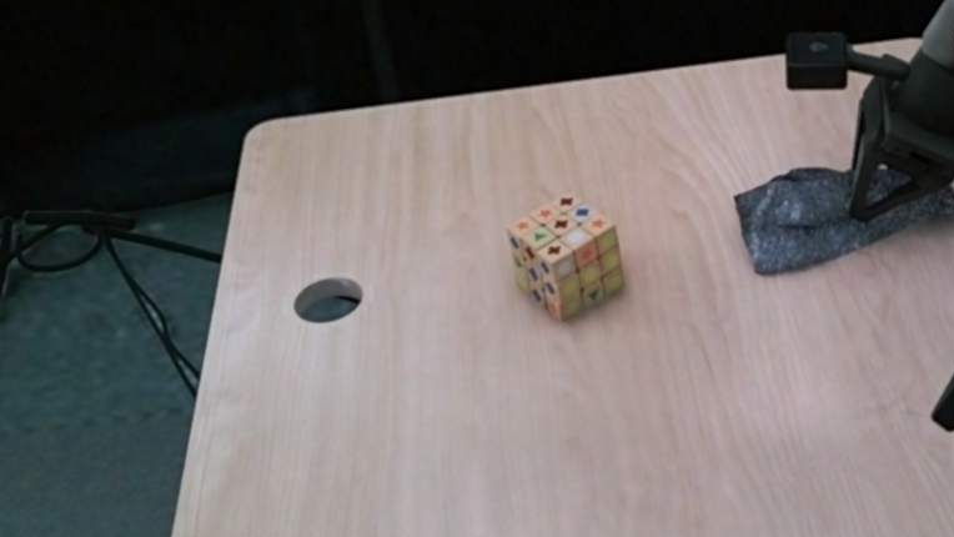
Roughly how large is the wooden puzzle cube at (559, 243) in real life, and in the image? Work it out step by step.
Real size ≈ 7.8 cm
Edges: (539, 207), (594, 303)
Size in pixels = sqrt((594 - 539)^2 + (303 - 207)^2) = 111 px
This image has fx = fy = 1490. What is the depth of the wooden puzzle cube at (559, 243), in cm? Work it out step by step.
Depth = focal length * real size / size in pixels = 1490 * 7.8 / 111 = 104.7 cm
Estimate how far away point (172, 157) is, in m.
2.327
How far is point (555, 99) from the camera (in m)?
1.277
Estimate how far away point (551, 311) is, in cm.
105.6
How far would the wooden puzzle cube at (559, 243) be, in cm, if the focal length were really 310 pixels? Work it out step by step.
Depth = focal length * real size / size in pixels = 310 * 7.8 / 111 = 21.8 cm
